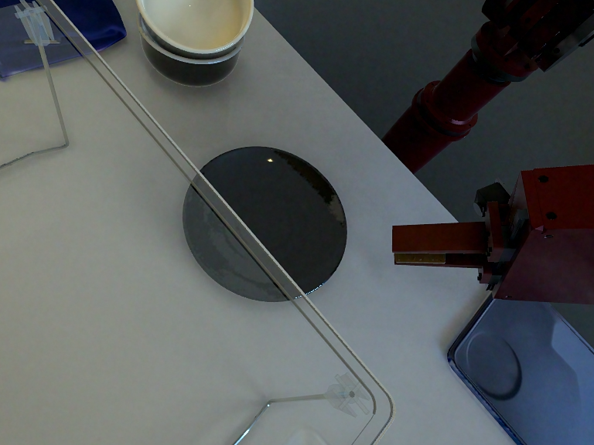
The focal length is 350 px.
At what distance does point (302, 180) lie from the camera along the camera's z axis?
349 mm

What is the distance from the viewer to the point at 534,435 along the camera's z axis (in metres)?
0.336

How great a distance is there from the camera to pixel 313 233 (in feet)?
1.095

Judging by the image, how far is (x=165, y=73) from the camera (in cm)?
33.3

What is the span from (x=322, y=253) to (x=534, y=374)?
247mm

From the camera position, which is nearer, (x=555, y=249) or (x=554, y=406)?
(x=555, y=249)

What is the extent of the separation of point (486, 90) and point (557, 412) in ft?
1.810

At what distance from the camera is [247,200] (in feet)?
1.080

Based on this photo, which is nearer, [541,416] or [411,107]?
[541,416]

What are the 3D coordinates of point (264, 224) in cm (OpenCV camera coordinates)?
(-3.2, 0.2, 32.6)

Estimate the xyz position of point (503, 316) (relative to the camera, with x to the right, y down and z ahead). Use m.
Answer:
(0.214, 0.098, 0.380)

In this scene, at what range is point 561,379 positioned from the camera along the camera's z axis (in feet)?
1.216

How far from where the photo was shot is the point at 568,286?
10.99 inches

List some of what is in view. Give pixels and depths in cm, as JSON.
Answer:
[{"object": "black cup", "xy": [196, 78], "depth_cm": 33.6}]

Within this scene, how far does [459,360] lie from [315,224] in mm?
188

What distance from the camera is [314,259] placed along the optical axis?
32.0 cm

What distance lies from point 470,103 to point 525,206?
57.6 cm

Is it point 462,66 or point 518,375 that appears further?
point 462,66
